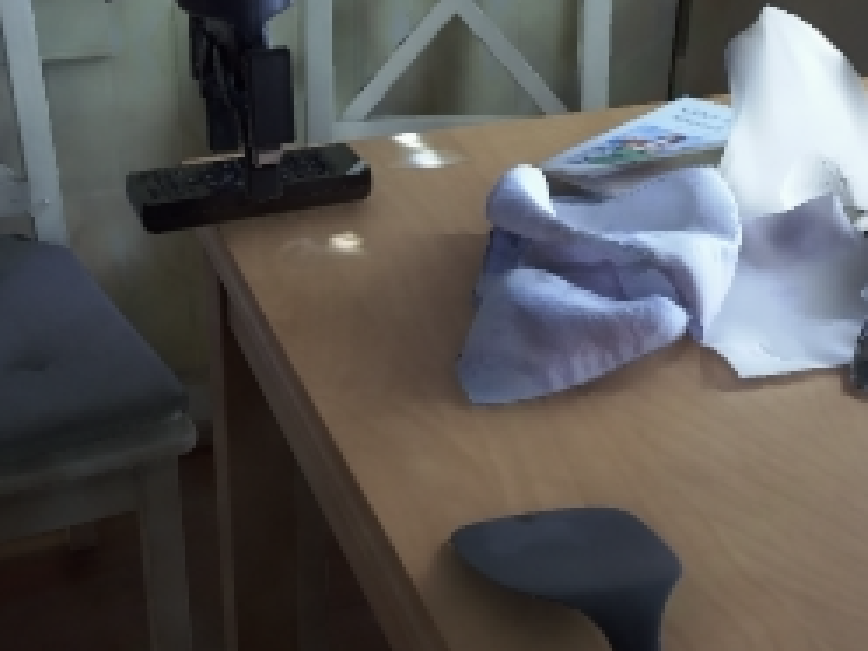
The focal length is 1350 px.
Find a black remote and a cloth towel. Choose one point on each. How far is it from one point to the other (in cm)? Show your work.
Black remote: pixel (316, 180), depth ≈ 91.0 cm
Cloth towel: pixel (680, 257), depth ≈ 76.2 cm
Gap across the image ≈ 22.4 cm
Depth gap = 91.0 - 76.2 = 14.8 cm
Straight-line distance = √(gap across the image² + depth gap²) = √(22.4² + 14.8²) = 26.8 cm
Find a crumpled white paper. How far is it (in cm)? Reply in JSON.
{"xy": [789, 159], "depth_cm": 91.8}
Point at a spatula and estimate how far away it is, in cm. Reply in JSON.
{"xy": [624, 561], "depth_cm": 56.8}
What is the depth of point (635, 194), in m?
0.878
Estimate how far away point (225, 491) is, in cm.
109.2
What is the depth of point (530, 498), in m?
0.650
